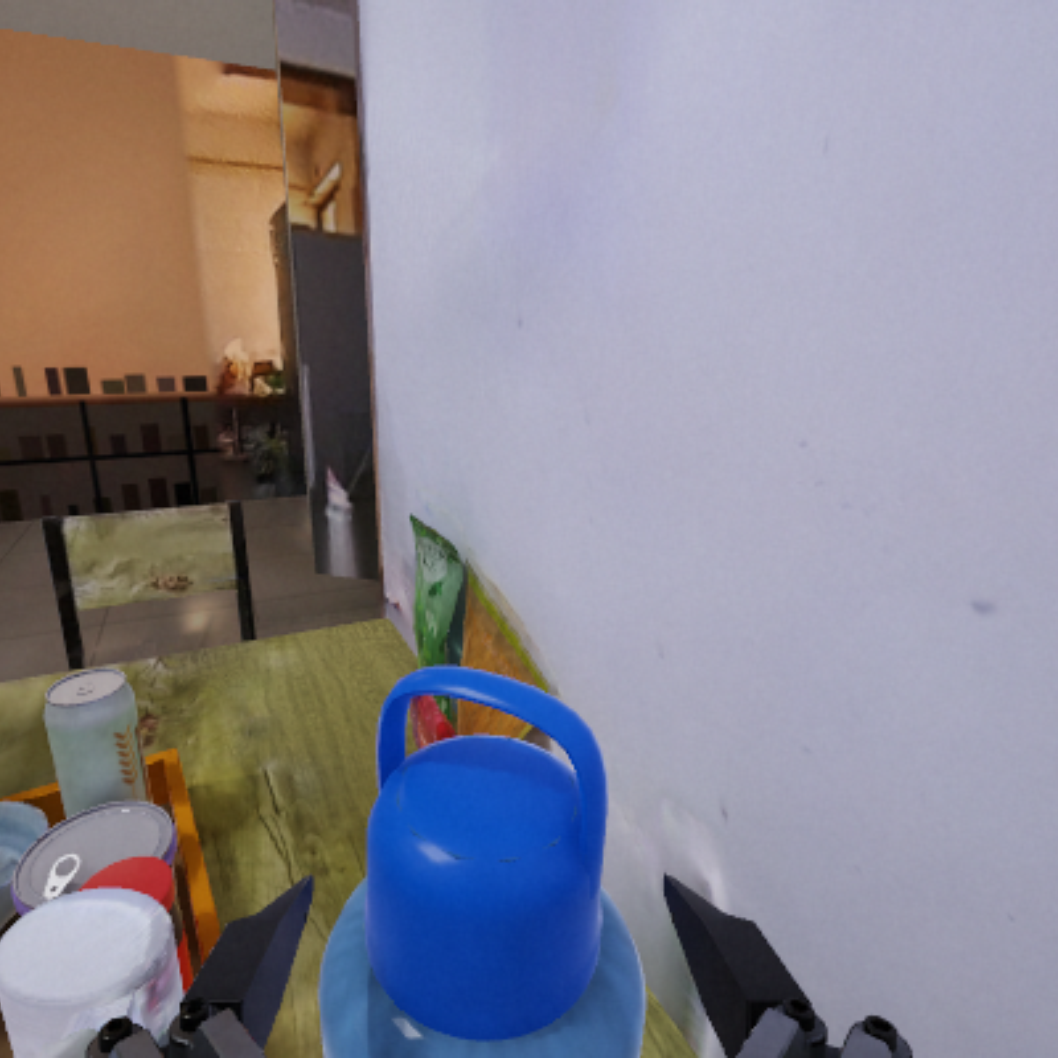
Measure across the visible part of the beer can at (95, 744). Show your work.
True size ≈ 10.7 cm
Edges: (83, 672), (106, 803)
Apparent size = √((106 − 83)² + (803 − 672)²) = 133 px
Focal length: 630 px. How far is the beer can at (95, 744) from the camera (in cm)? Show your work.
Depth = focal length × true size ÷ apparent size = 630 × 10.7 ÷ 133 = 50.7 cm
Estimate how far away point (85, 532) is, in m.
1.177
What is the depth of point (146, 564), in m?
1.231
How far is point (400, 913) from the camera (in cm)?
17.2
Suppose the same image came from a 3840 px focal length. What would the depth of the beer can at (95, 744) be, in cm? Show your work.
Depth = focal length × true size ÷ apparent size = 3840 × 10.7 ÷ 133 = 308.9 cm
